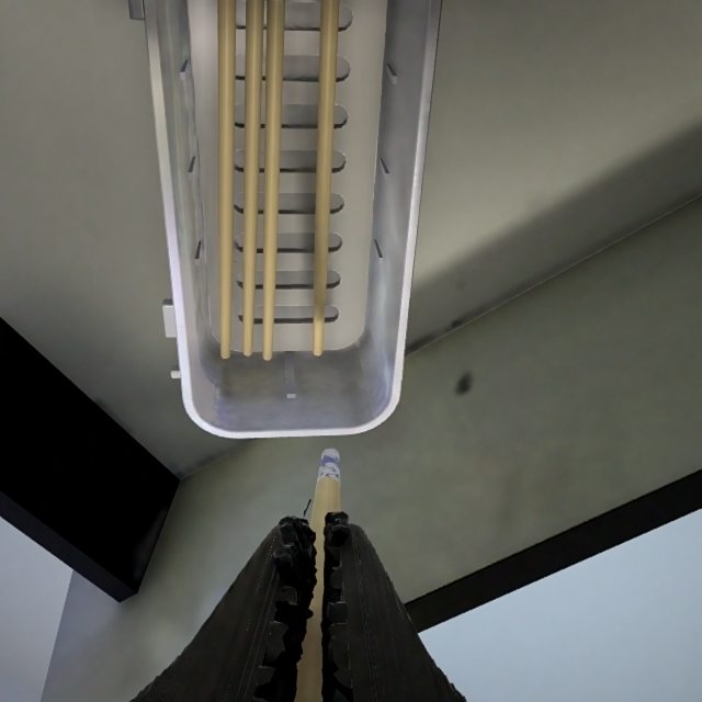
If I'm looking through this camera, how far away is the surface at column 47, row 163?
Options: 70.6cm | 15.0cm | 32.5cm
32.5cm
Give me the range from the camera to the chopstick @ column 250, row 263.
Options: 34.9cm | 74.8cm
34.9cm
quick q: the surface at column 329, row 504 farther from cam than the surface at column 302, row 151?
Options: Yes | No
No
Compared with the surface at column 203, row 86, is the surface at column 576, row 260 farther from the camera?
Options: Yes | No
Yes
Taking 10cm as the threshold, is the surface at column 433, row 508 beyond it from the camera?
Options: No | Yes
Yes
